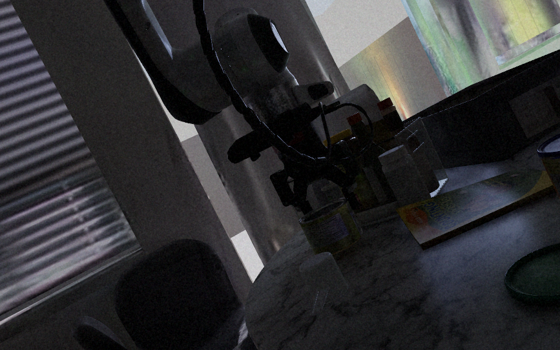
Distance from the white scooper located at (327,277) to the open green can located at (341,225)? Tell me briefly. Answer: Around 138 millimeters.
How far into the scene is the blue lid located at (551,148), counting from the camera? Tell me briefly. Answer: Maybe 447 millimeters.
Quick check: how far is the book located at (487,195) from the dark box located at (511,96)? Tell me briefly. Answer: Best guess: 264 millimeters.
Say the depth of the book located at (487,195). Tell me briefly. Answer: I'd estimate 569 millimeters.
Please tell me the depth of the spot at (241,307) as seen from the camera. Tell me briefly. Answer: Depth: 1621 millimeters.
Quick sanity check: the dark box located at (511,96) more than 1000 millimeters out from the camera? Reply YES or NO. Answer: NO
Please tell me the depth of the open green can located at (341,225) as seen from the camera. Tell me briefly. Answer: 631 millimeters or so.
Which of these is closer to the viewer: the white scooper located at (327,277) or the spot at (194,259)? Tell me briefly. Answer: It's the white scooper located at (327,277).
